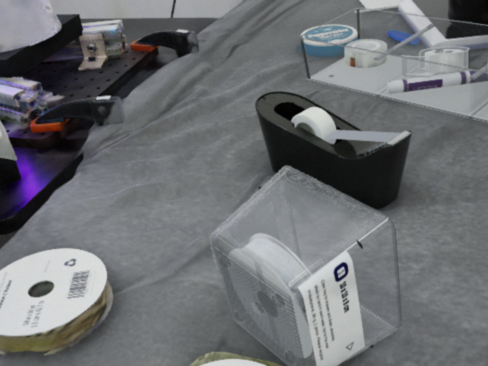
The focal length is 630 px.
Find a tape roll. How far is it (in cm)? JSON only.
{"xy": [321, 128], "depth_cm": 56.2}
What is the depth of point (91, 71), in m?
0.88
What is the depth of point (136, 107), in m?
0.75
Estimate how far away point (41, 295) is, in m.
0.49
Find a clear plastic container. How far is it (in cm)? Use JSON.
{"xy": [320, 306], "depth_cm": 36.2}
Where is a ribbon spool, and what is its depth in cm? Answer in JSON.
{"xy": [55, 316], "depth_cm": 44.5}
